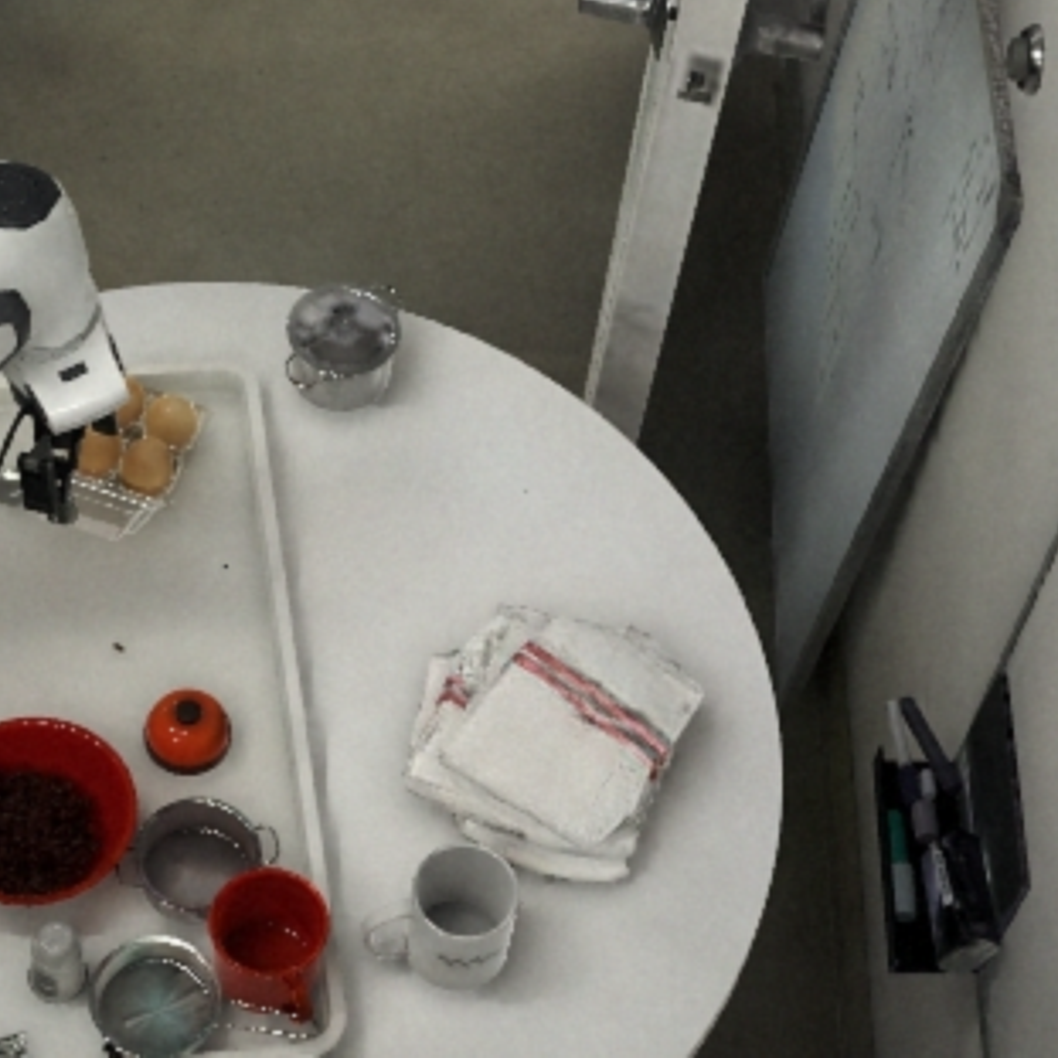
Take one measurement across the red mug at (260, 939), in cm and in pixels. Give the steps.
True size ≈ 8.6 cm
Opposite edges: (208, 929), (320, 952)
Apparent size = √((320 - 208)² + (952 - 929)²) = 114 px
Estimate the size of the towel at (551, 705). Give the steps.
True size ≈ 16.2 cm
Opposite edges: (484, 666), (661, 768)
Apparent size = √((661 - 484)² + (768 - 666)²) = 204 px
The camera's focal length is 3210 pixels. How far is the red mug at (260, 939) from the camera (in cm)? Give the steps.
Distance from the camera = focal length × true size / apparent size = 3210 × 8.6 / 114 = 242.2 cm
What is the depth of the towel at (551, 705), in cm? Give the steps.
Distance from the camera = focal length × true size / apparent size = 3210 × 16.2 / 204 = 254.9 cm
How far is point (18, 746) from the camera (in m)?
2.529
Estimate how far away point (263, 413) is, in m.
2.781
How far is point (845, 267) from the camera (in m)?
3.366
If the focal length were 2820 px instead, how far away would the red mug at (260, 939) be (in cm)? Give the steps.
Distance from the camera = focal length × true size / apparent size = 2820 × 8.6 / 114 = 212.7 cm
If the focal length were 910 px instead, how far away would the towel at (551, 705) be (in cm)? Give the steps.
Distance from the camera = focal length × true size / apparent size = 910 × 16.2 / 204 = 72.3 cm
